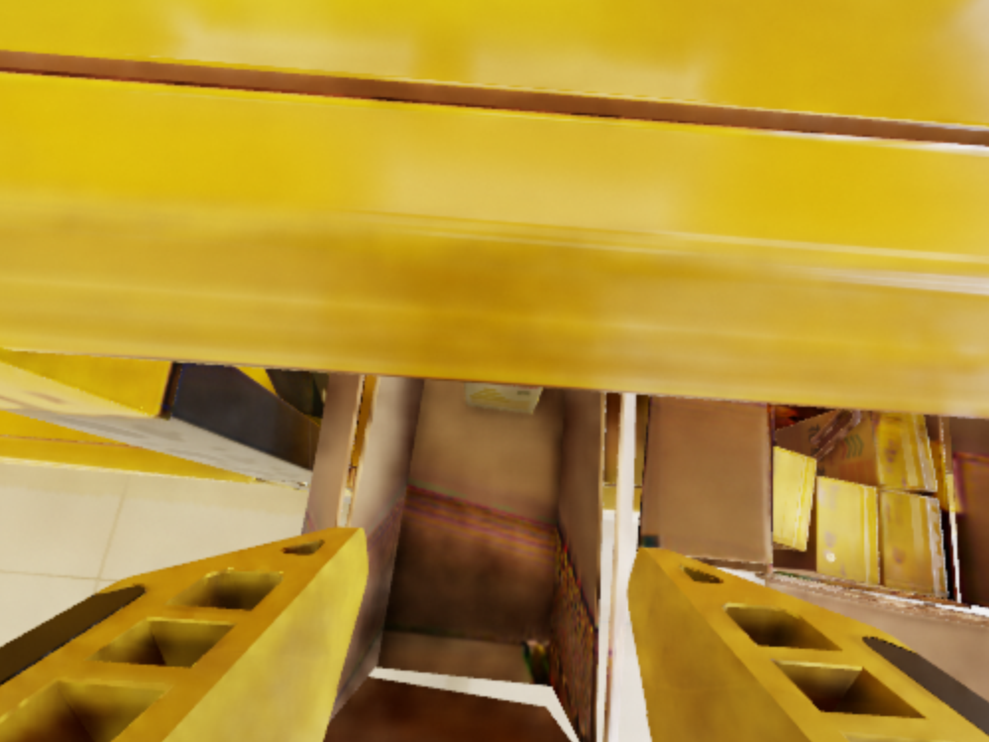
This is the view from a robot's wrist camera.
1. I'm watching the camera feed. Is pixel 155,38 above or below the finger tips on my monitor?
Above
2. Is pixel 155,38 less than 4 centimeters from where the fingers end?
No
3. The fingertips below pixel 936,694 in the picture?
No
